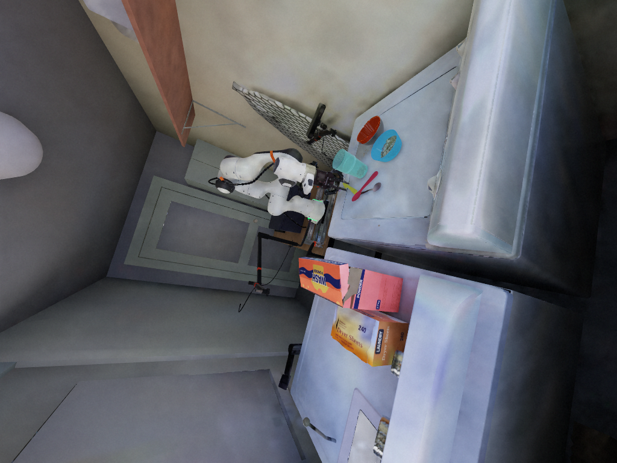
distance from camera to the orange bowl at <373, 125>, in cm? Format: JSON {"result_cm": 83.3}
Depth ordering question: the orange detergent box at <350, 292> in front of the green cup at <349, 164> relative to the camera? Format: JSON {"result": true}
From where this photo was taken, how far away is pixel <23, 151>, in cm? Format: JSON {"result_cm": 72.3}
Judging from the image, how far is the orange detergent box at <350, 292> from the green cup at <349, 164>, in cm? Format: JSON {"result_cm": 54.0}
